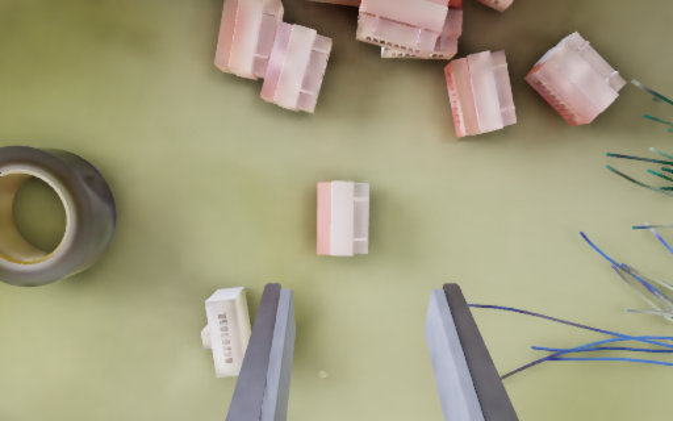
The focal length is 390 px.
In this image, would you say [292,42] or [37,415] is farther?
[37,415]

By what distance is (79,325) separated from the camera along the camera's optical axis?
0.182 metres

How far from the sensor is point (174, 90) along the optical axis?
171 mm

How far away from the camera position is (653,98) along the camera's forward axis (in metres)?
0.167

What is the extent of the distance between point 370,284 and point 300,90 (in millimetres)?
90

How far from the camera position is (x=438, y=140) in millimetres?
172

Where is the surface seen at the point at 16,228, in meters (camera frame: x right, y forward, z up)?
(-0.146, 0.178, -0.008)

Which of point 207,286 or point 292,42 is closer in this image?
point 292,42

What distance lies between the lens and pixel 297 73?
15.6 cm

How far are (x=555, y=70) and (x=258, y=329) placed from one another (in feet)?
0.489

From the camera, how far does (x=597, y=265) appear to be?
0.177 metres

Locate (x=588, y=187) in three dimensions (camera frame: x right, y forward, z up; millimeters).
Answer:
(112, 173, 10)

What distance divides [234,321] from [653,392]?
0.644 ft

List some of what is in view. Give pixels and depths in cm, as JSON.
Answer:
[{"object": "dark grey tape roll", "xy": [17, 259], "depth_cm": 16.3}, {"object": "connector housing", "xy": [293, 61], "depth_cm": 15.6}]

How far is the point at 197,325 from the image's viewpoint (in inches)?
7.15

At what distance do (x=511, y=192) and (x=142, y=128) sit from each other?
0.166 m

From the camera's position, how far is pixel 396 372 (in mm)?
183
